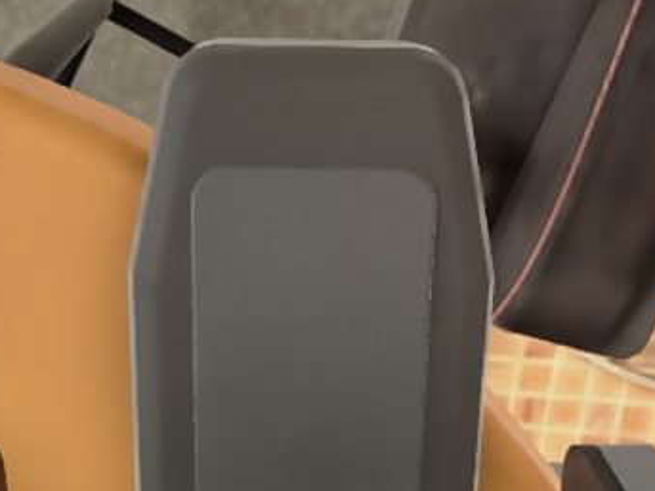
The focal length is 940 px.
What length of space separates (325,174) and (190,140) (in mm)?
13

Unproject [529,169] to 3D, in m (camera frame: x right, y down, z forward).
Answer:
(0.152, -0.057, 0.707)

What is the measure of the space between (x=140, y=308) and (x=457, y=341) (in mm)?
33

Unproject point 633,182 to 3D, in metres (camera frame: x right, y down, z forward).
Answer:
(0.214, -0.044, 0.661)

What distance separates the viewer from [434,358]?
3.81 inches

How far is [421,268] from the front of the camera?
93 mm

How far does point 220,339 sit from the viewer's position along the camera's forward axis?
0.311 feet

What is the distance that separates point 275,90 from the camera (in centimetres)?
8.9

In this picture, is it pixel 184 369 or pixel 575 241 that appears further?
pixel 575 241

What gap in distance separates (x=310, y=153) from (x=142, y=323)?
0.025 metres

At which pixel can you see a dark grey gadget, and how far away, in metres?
[293, 362], 0.096 metres

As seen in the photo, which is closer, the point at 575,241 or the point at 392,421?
the point at 392,421

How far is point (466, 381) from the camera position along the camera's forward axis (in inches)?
3.85

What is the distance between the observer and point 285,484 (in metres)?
0.100

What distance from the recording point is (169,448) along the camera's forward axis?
9.9cm

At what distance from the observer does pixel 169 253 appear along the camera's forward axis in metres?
0.093
